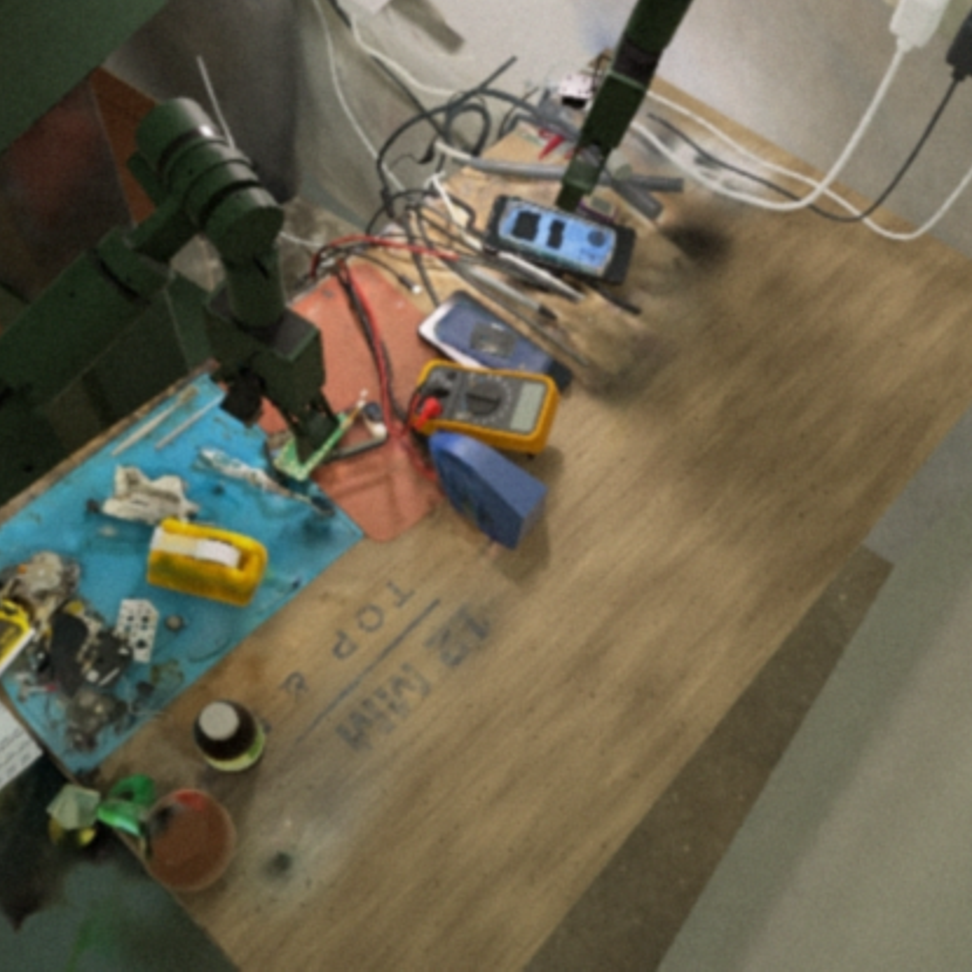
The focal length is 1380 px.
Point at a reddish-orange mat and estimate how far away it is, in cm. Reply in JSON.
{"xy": [380, 476], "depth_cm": 140.9}
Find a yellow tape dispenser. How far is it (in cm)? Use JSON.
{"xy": [223, 560], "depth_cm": 129.2}
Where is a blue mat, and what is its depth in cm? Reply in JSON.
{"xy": [115, 572], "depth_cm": 133.6}
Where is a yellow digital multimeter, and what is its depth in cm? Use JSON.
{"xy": [504, 396], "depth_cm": 139.1}
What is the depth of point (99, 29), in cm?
119.2
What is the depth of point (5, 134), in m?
1.161
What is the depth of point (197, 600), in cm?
133.3
